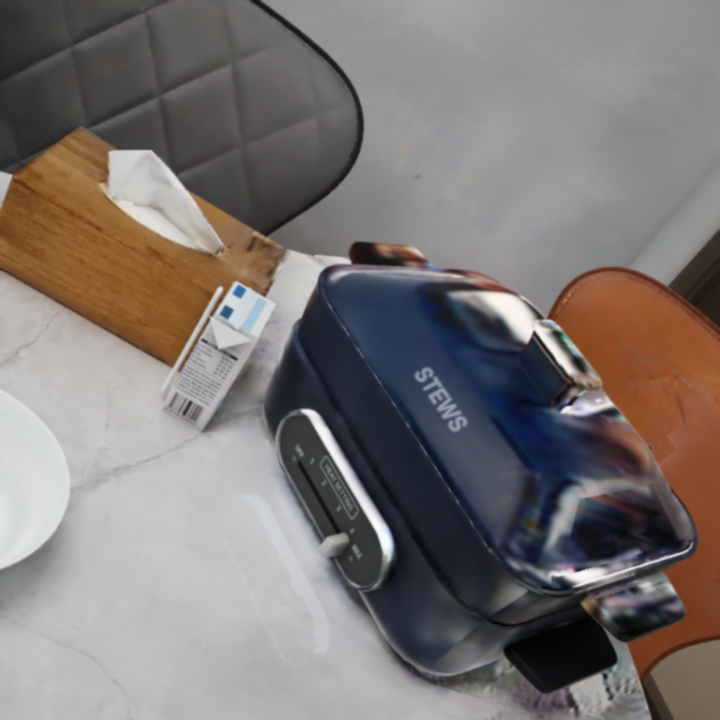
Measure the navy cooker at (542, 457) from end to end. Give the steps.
Actual span ≈ 27.9 cm
Opposite edges: (420, 270), (618, 573)
Apparent span = √((618 − 420)² + (573 − 270)²) = 362 px
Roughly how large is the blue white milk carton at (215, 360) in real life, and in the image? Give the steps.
Actual span ≈ 12.4 cm
Opposite edges: (181, 421), (254, 292)
Apparent span = √((254 − 181)² + (421 − 292)²) = 148 px
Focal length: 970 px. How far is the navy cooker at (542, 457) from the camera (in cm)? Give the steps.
Distance = focal length × actual span ÷ apparent span = 970 × 27.9 ÷ 362 = 74.8 cm
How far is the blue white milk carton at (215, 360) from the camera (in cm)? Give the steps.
Distance = focal length × actual span ÷ apparent span = 970 × 12.4 ÷ 148 = 81.3 cm
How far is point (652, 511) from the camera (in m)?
0.730
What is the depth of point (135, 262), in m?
0.790
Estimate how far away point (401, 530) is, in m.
0.691
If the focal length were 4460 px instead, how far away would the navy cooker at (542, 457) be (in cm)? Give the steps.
Distance = focal length × actual span ÷ apparent span = 4460 × 27.9 ÷ 362 = 343.7 cm
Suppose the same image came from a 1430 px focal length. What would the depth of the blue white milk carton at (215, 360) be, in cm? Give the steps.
Distance = focal length × actual span ÷ apparent span = 1430 × 12.4 ÷ 148 = 119.8 cm
